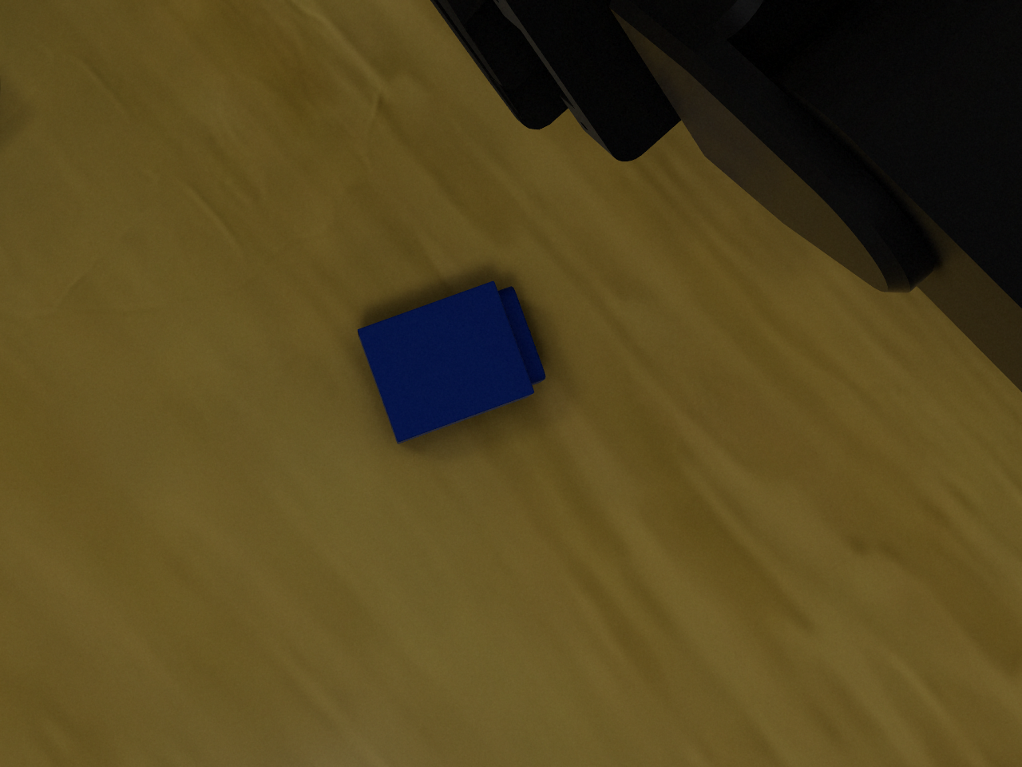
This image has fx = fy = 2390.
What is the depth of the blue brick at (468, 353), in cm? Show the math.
Real span ≈ 4.4 cm
Endpoints: (376, 387), (530, 331)
Span in the image = √((530 − 376)² + (387 − 331)²) = 164 px
Depth = focal length × real span / span in the image = 2390 × 4.4 / 164 = 64.1 cm
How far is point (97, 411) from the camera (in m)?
0.66
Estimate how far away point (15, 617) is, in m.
0.66
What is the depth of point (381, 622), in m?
0.66
